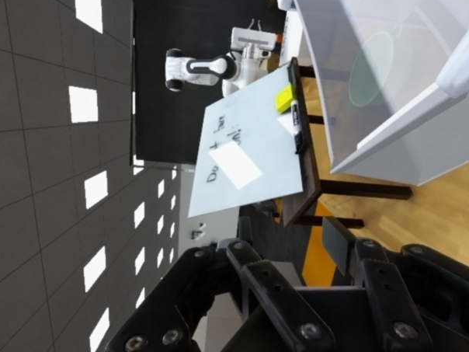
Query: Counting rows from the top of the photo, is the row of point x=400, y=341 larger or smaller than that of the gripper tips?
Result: Larger
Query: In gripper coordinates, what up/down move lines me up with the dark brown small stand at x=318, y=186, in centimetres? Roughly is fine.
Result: Down: 4 centimeters
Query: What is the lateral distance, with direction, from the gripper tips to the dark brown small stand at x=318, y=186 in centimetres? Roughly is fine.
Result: Right: 11 centimeters
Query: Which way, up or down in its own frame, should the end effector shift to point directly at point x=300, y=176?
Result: Down
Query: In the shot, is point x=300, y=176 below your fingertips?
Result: No
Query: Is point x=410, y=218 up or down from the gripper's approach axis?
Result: Down
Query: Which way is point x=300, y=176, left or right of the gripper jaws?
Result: Right
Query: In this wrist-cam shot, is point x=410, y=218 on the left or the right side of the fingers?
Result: Right
